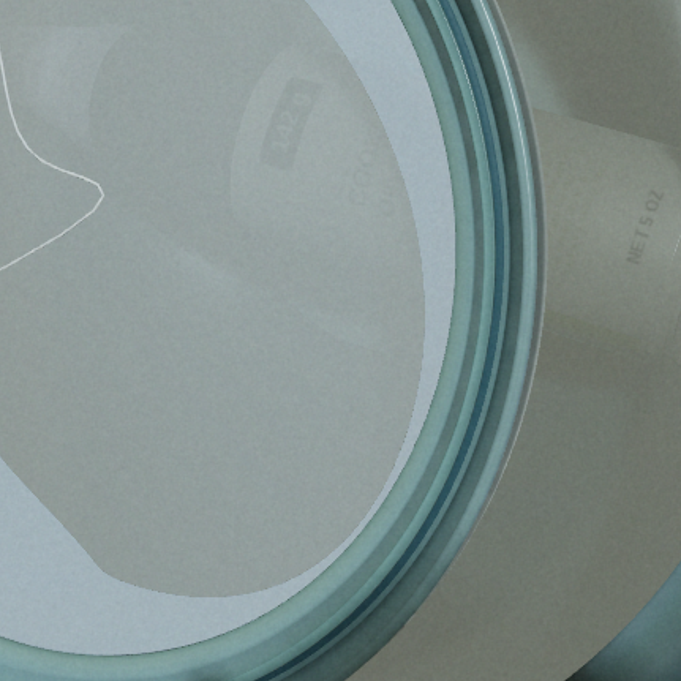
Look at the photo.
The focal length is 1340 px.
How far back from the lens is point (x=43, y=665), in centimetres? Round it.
30 centimetres
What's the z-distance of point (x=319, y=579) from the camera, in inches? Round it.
11 inches
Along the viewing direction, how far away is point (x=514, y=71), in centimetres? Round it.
24 centimetres
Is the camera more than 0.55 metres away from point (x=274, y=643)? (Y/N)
N
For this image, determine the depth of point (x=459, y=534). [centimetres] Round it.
25 centimetres
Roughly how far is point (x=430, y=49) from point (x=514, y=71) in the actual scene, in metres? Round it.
0.02 metres
